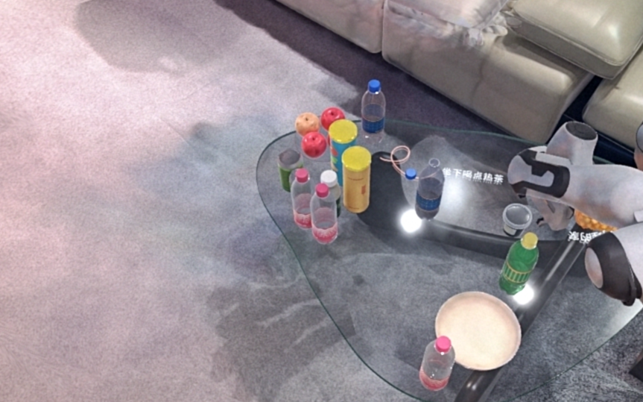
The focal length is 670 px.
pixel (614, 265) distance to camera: 1.04 meters
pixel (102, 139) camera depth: 2.46 meters
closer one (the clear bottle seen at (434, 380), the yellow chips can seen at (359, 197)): the clear bottle
